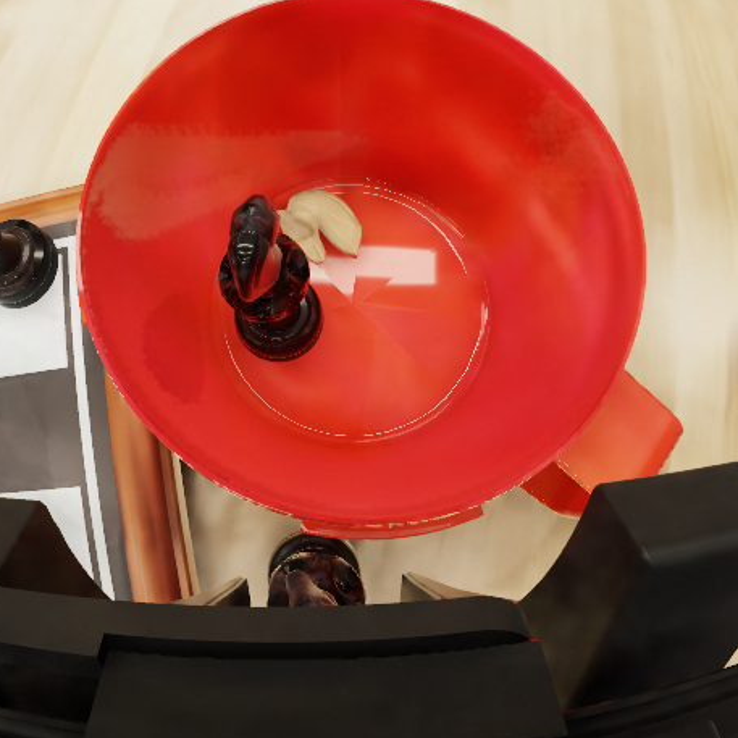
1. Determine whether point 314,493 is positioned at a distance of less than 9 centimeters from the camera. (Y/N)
N
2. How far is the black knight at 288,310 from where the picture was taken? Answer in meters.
0.160 meters
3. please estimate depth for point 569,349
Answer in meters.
0.162 meters
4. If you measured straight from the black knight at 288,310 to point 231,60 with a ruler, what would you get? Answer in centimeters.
7.4 centimeters
